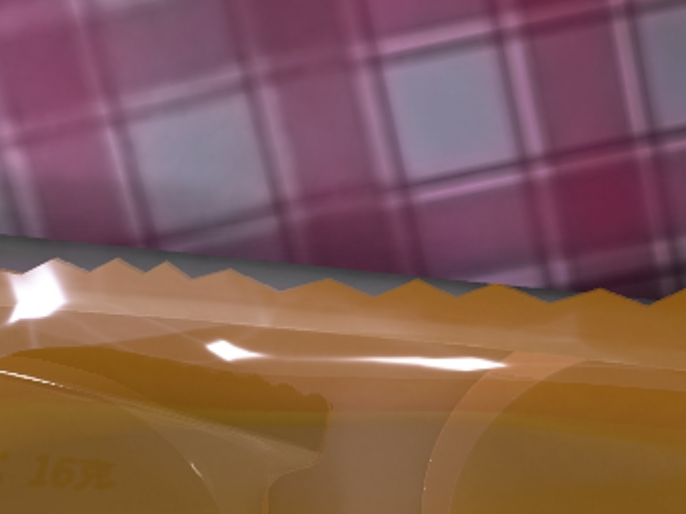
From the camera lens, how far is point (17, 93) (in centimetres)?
19.1

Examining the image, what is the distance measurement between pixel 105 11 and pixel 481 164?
4.2 centimetres

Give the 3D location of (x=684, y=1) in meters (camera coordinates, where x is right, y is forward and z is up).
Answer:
(0.035, 0.184, 0.026)

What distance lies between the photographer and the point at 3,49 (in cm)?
18.9

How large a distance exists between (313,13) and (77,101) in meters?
0.026

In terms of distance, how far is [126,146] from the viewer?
0.192 meters

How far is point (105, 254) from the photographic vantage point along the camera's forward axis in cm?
18.6

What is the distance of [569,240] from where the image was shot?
0.632 feet

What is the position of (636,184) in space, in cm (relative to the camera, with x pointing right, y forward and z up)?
(3.1, 19.0, 0.8)

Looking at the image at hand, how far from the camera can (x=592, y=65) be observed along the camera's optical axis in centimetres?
18.7

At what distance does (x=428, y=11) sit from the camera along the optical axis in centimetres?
18.6

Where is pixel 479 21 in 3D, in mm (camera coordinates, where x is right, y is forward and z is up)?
(14, 186, 24)

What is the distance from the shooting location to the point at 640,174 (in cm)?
19.0

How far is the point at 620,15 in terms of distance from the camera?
18.5 cm
